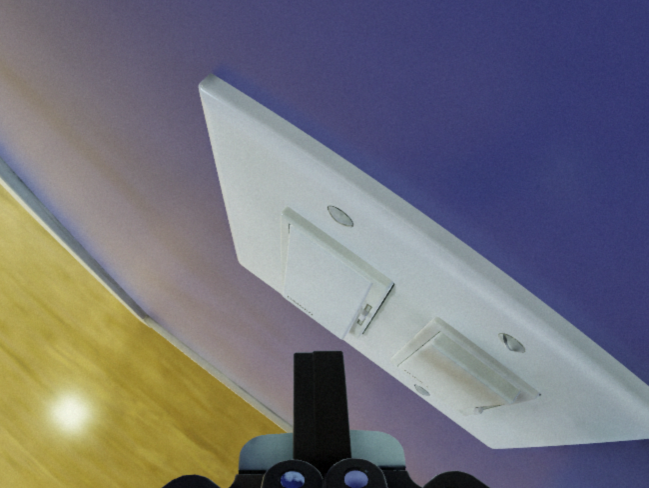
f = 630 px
- Estimate the camera's range to the light switch at (329, 307). (Unit: millimeters)
= 190
- Guess how far the switch plate at (448, 276) is from the lens. (Unit: millimeters)
= 127
- Quick one: the spot at (326, 376) nearer the lens than the spot at (341, 349)?
= Yes.
